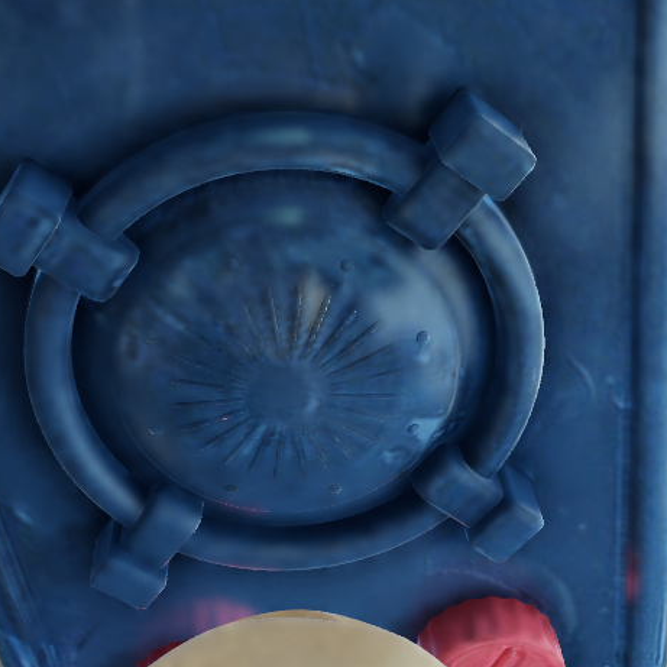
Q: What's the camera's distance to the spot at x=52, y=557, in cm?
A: 16 cm.
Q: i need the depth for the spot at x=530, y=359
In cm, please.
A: 14 cm.
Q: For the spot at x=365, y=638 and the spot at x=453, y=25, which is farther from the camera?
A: The spot at x=453, y=25.
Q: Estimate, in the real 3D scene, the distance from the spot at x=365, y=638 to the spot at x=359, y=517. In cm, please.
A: 8 cm.
